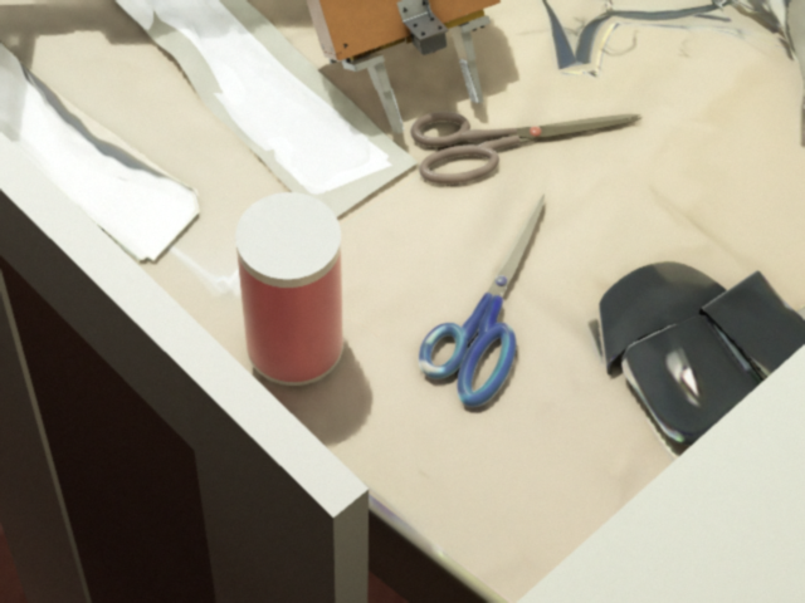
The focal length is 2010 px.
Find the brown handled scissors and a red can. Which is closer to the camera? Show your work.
Brown handled scissors: pixel (575, 126), depth ≈ 177.9 cm
Red can: pixel (281, 236), depth ≈ 152.5 cm
Compare the depths: 152.5 < 177.9
Closer to the camera: red can
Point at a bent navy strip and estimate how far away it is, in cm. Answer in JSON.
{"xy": [564, 52], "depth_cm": 182.8}
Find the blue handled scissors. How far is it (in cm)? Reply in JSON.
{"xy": [479, 319], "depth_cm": 166.3}
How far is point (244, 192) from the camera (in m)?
1.743
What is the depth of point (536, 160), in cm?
176.6
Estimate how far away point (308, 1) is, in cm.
172.3
